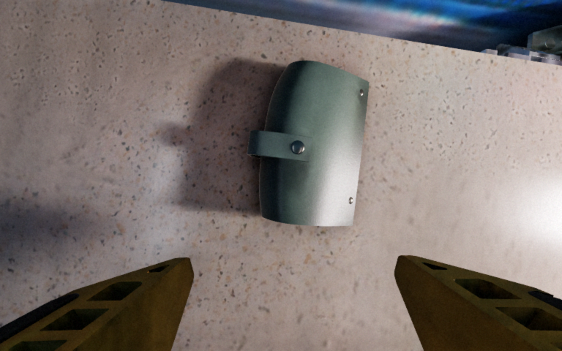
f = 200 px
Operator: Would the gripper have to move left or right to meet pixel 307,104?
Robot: right
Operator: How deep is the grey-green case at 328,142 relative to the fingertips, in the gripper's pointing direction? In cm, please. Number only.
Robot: 5.5
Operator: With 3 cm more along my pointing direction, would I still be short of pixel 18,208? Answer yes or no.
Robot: Yes.
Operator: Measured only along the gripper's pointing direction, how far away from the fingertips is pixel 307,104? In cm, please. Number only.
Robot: 5.9
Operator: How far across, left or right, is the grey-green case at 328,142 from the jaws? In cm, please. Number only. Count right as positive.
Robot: 2.4
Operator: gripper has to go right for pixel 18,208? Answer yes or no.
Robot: No.
